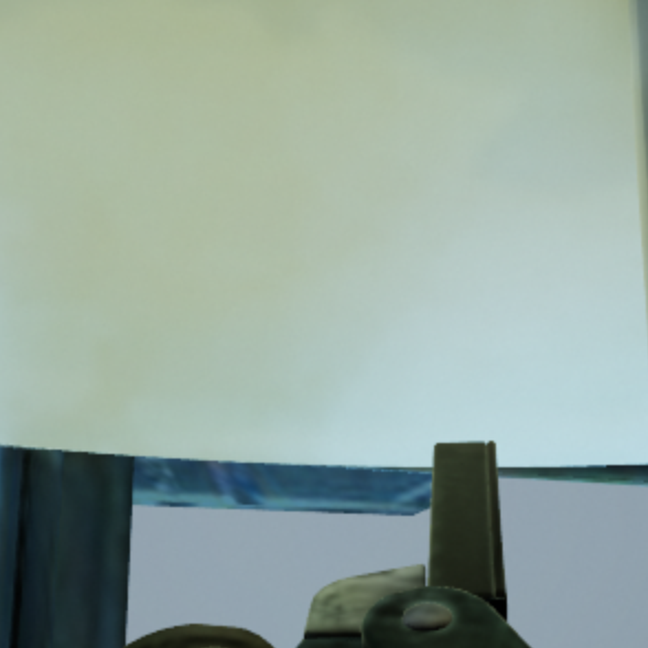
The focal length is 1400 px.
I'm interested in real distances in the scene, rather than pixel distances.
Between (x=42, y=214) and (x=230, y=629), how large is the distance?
255mm

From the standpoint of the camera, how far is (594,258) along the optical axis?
1.283 ft

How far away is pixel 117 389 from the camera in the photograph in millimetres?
534

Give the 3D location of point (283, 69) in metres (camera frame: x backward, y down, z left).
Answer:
(-0.282, -0.051, 0.008)

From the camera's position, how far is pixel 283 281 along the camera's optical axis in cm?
41.1

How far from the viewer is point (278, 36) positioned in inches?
10.59

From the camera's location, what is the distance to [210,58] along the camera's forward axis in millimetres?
278

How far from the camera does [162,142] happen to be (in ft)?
1.040

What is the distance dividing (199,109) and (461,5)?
0.226 ft

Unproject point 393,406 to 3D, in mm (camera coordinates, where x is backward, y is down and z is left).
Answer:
(-564, 33, -28)

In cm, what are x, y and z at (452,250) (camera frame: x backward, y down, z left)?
(-38.4, -2.0, -3.6)

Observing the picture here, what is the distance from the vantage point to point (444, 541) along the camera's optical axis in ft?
0.449

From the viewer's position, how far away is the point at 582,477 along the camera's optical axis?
1.441 metres

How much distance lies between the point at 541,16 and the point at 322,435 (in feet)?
1.224

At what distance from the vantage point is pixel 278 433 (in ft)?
2.001
